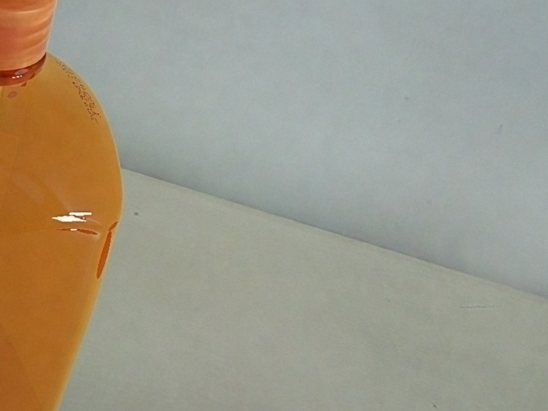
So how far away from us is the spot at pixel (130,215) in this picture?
around 55.2 cm
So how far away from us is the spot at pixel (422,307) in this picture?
around 58.3 cm
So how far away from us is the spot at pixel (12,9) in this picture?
around 21.1 cm
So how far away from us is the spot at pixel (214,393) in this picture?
around 46.3 cm
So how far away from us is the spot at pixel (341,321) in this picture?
around 54.4 cm
